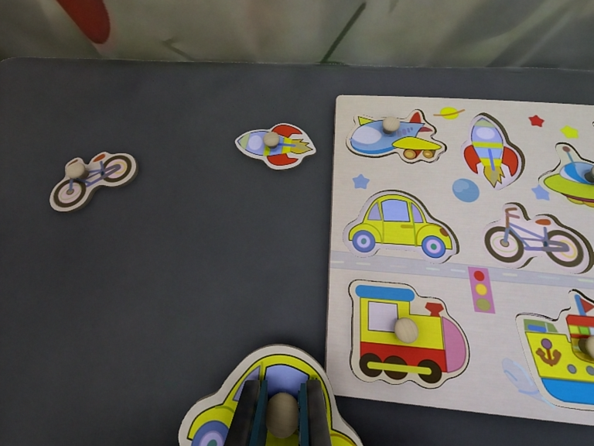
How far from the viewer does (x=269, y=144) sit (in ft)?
0.561

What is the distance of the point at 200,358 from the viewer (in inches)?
5.39

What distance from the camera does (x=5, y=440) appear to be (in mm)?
126

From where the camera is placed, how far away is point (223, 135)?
188 mm

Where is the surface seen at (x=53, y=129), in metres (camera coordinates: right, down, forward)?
(-0.221, -0.085, 0.195)

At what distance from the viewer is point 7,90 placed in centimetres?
21.0

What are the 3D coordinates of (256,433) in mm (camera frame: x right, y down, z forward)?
(-12, 63, 64)

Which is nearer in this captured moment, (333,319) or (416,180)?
(333,319)

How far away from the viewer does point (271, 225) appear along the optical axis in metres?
0.162

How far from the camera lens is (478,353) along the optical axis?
127 mm

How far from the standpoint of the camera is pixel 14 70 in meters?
0.219

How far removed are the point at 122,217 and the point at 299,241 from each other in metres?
0.139

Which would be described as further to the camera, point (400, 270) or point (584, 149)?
point (584, 149)

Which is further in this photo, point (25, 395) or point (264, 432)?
point (25, 395)

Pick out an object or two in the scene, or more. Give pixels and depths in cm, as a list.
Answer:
- pale wooden vehicle puzzle board (513, 235): 14.9 cm

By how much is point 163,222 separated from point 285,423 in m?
0.150

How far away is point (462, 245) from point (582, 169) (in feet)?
0.384

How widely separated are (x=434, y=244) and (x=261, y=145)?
0.153 meters
